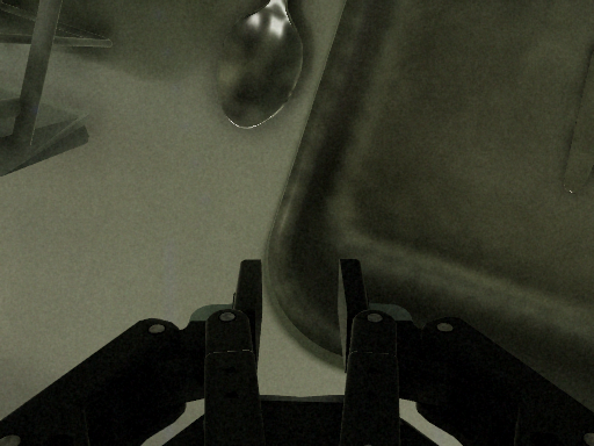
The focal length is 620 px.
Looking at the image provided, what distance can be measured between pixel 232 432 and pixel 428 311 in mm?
290

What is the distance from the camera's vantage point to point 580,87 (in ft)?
1.302

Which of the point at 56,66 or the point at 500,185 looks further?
the point at 500,185

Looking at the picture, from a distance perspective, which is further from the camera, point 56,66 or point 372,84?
point 372,84

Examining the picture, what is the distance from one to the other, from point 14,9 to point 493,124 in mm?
286

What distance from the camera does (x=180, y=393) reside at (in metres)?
0.168

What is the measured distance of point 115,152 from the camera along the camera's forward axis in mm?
298

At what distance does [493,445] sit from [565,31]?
0.318 metres

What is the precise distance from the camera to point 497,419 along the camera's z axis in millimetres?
150

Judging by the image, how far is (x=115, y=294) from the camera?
12.50 inches

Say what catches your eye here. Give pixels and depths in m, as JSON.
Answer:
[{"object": "metal utensil", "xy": [243, 84], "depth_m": 0.278}]

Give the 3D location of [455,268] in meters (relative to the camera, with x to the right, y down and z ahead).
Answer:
(0.110, 0.032, 0.432)

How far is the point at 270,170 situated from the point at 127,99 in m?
0.074

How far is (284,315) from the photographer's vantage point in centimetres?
32.2

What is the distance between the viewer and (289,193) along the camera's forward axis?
0.309m

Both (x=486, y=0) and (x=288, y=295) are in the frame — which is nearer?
(x=288, y=295)

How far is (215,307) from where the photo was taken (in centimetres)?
18.7

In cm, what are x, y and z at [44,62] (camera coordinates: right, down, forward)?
(-7.7, -4.9, 19.1)
